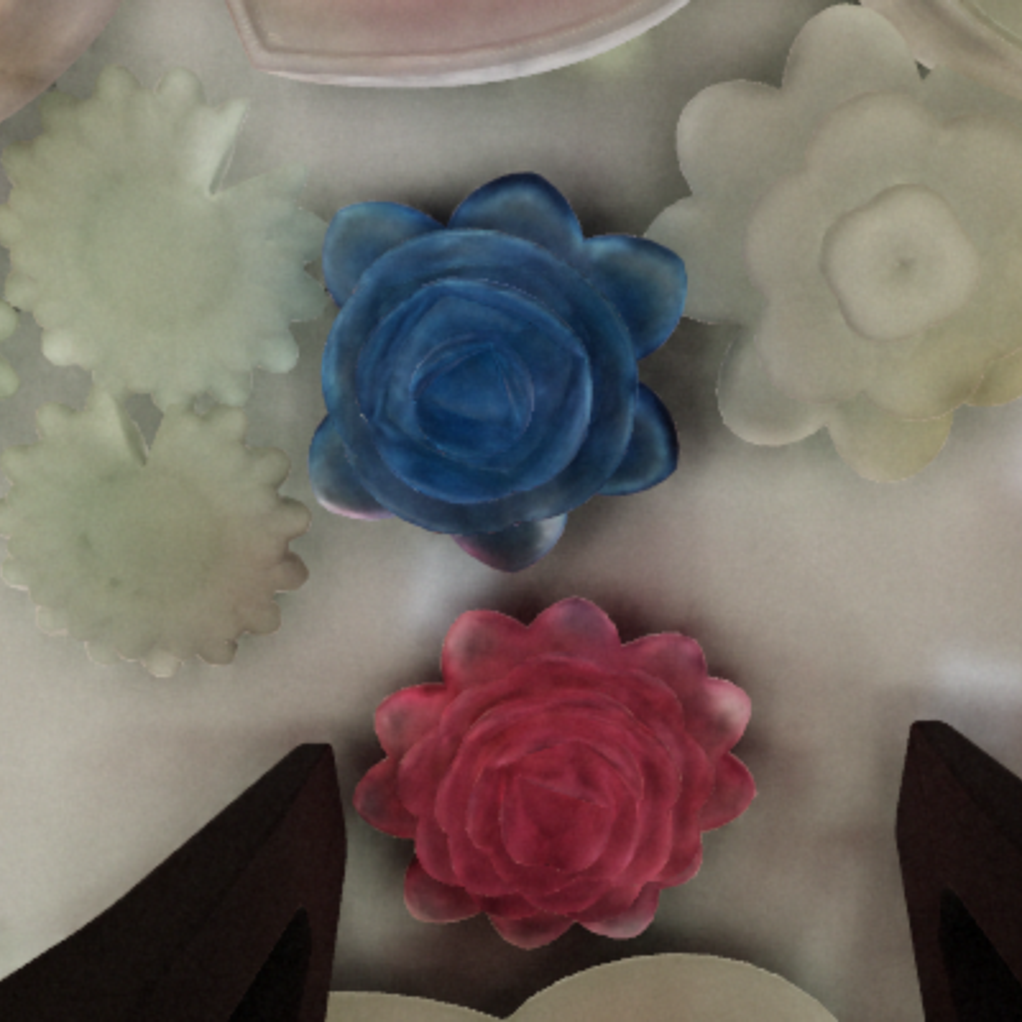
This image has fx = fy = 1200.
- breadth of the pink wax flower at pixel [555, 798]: 1.5 inches
